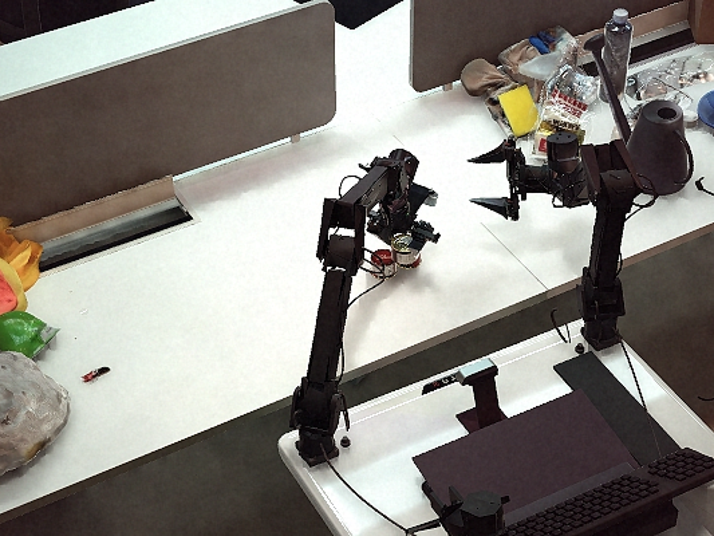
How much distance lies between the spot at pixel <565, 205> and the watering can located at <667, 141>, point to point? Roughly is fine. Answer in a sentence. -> A string stretched from the spot at pixel <565, 205> to the watering can located at <667, 141> would measure 0.4 metres.
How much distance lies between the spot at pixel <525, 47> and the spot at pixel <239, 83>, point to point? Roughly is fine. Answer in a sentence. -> A string stretched from the spot at pixel <525, 47> to the spot at pixel <239, 83> would measure 0.7 metres.
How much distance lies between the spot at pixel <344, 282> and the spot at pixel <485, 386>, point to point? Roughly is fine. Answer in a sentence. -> A string stretched from the spot at pixel <344, 282> to the spot at pixel <485, 386> would measure 0.3 metres.
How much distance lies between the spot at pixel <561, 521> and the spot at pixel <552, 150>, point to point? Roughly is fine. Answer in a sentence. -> A string stretched from the spot at pixel <561, 521> to the spot at pixel <552, 150> would measure 0.8 metres.
